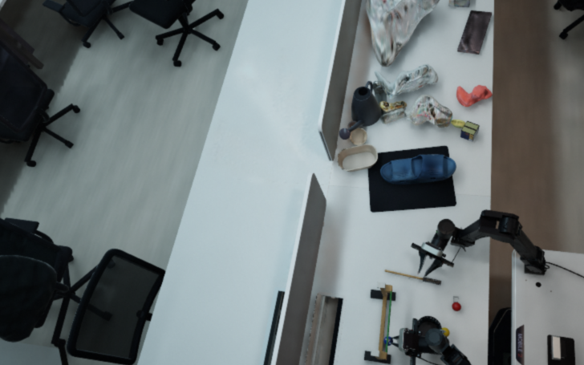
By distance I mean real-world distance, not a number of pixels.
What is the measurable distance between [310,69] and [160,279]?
138.1cm

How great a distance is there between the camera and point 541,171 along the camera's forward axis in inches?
103.53

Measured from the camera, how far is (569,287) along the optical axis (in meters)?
1.666

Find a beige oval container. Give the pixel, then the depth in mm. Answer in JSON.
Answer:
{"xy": [368, 157], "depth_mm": 2113}

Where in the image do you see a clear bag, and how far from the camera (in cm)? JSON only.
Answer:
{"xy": [413, 77], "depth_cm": 212.7}

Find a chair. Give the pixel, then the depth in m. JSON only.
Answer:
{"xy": [14, 257], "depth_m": 2.130}

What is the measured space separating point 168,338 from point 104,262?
1.453 feet

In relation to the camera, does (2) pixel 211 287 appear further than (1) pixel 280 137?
No

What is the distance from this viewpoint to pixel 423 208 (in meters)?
1.945

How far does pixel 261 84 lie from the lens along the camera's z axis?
8.164ft

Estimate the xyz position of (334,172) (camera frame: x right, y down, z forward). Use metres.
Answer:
(0.205, -0.050, 2.135)

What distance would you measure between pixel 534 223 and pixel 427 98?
1068 mm

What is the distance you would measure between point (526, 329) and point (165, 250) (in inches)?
87.77

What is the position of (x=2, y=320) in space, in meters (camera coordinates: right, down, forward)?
(-1.331, 0.634, 2.058)

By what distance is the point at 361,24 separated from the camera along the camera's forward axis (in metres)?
2.490

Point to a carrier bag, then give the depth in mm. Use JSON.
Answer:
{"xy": [392, 30], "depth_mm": 2296}

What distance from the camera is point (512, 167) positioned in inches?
105.69

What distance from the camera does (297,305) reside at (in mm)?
1693

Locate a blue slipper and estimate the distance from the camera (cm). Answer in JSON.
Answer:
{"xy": [417, 172], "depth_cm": 197.1}

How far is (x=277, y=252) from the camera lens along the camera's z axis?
6.670 feet

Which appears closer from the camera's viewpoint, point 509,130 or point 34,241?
point 34,241
